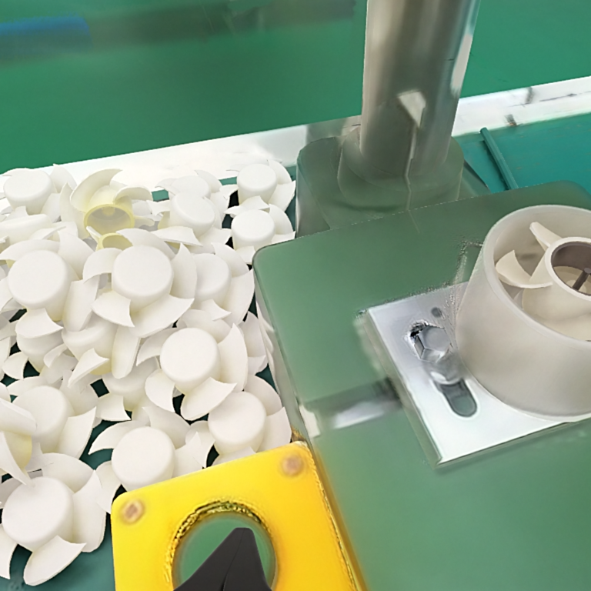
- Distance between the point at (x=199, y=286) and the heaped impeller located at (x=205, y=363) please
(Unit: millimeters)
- 39 millimeters
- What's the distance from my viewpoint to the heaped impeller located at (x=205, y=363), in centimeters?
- 21.0 centimeters
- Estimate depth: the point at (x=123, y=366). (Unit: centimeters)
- 21.7 centimeters
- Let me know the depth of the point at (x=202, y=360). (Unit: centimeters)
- 21.1 centimeters
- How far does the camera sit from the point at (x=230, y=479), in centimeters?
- 17.0 centimeters
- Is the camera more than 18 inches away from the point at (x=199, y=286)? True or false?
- false
